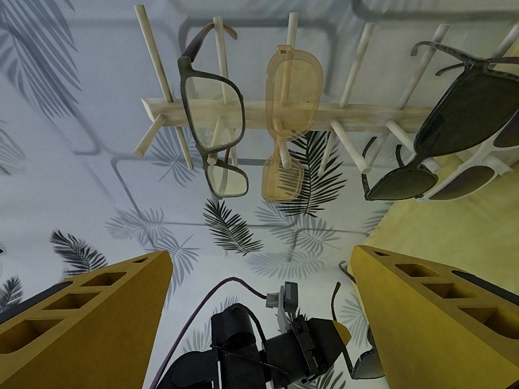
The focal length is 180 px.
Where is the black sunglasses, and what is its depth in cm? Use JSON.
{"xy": [457, 118], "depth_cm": 13.2}
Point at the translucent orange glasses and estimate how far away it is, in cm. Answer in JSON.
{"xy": [292, 71], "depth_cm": 13.0}
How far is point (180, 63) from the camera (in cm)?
10.6
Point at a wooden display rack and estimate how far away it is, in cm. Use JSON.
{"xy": [388, 116], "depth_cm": 20.0}
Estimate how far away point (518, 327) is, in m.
0.044
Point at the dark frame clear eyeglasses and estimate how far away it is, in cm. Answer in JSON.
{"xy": [222, 131], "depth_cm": 13.4}
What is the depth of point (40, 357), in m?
0.039
